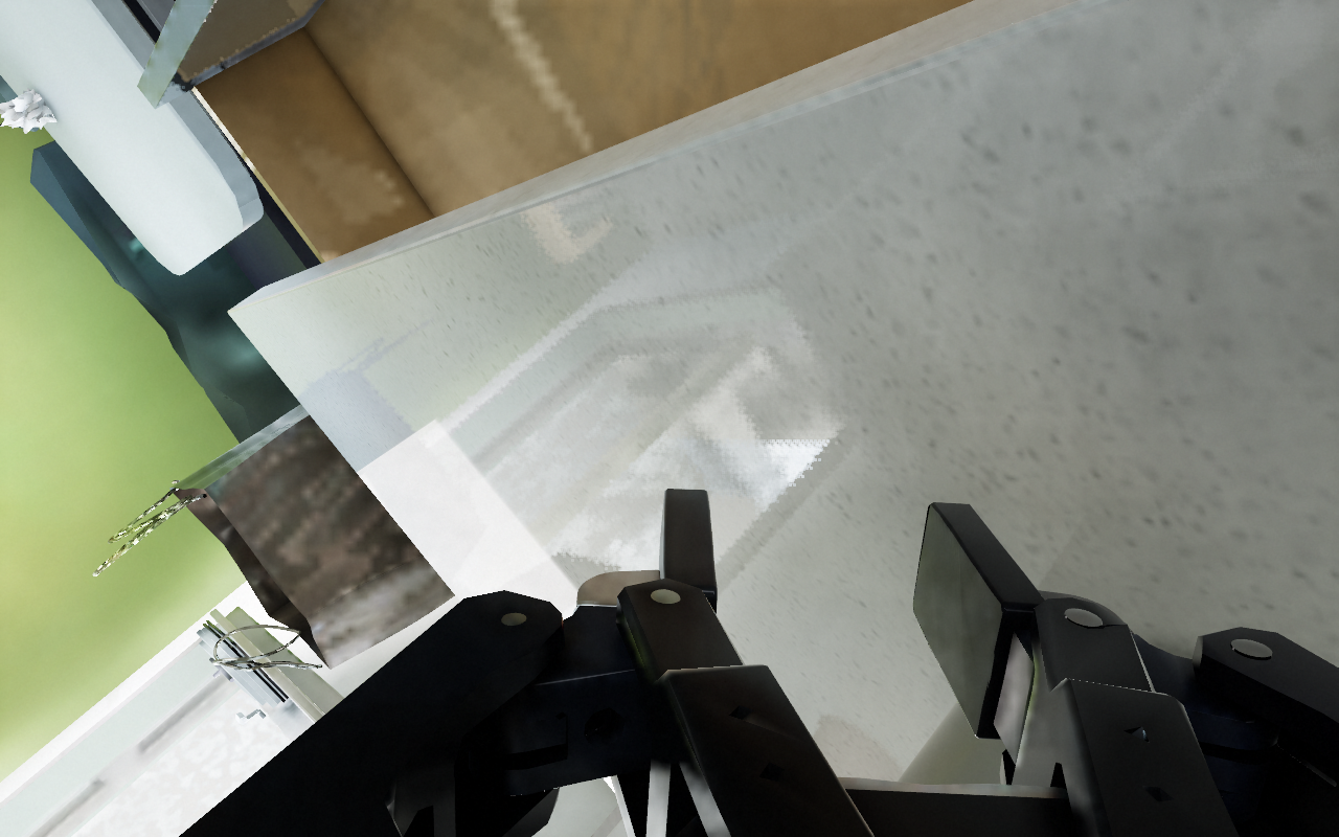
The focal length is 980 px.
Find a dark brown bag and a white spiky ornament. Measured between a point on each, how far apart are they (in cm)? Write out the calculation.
Dark brown bag: at (346, 591), depth ≈ 101.5 cm
White spiky ornament: at (27, 110), depth ≈ 156.7 cm
Offset in the image plane ≈ 96.4 cm
Depth offset = 156.7 - 101.5 = 55.2 cm
Distance = √(offset in the image plane² + depth offset²) = √(96.4² + 55.2²) = 111.1 cm
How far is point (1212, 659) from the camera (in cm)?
11.8
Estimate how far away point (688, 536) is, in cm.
14.6
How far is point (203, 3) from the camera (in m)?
0.553
